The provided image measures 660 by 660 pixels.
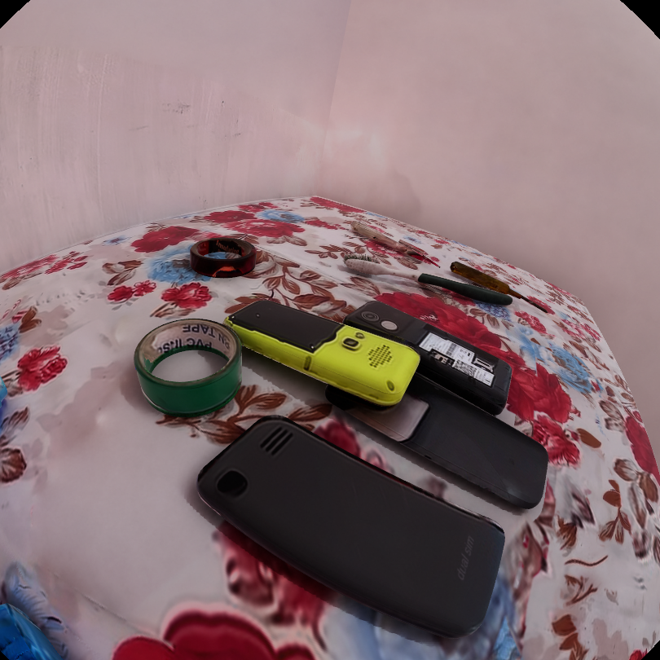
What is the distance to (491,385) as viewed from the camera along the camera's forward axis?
0.156 m

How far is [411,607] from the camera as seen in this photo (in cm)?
6.1

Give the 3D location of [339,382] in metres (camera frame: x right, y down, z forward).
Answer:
(0.004, 0.023, 0.133)

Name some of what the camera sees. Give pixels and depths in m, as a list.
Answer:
- black phone back cover (380,569): 0.072 m
- green tape roll (146,358): 0.128 m
- screwdriver (391,243): 0.384 m
- yellow phone (368,367): 0.138 m

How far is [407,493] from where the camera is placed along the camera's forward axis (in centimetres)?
9.6

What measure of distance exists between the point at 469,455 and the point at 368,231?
34.0 centimetres

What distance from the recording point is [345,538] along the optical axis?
0.080 meters

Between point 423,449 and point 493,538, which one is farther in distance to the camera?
point 423,449

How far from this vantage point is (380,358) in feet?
0.475

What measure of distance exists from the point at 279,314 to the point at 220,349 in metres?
0.039

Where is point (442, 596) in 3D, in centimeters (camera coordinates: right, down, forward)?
(3.4, 7.9, 6.4)

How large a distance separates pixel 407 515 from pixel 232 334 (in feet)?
0.358

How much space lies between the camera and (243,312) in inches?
6.65

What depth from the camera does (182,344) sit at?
5.95 inches

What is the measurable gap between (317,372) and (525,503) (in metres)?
0.110

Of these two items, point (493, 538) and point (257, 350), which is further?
point (257, 350)

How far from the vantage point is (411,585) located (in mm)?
67

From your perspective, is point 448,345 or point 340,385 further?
point 448,345
